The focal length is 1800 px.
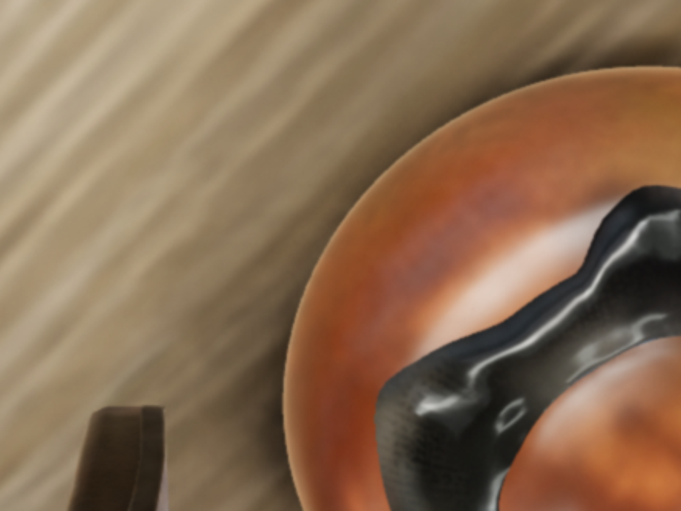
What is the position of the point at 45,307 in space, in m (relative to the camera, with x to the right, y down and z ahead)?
(-0.030, 0.005, 0.182)

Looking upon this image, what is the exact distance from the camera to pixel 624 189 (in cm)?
15.2

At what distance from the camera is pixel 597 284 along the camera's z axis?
15.2 cm

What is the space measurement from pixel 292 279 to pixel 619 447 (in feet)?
0.135

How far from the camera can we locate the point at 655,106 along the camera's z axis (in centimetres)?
15.6

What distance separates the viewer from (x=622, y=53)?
6.81 inches

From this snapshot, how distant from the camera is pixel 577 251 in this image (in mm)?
152

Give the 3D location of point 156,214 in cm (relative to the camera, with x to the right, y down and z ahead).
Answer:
(-1.8, -0.4, 17.8)

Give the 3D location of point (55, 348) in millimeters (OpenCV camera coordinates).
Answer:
(-29, 9, 183)

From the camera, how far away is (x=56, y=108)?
6.87 inches

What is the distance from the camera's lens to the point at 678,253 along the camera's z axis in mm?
151

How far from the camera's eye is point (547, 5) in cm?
17.1

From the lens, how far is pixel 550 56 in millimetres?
173
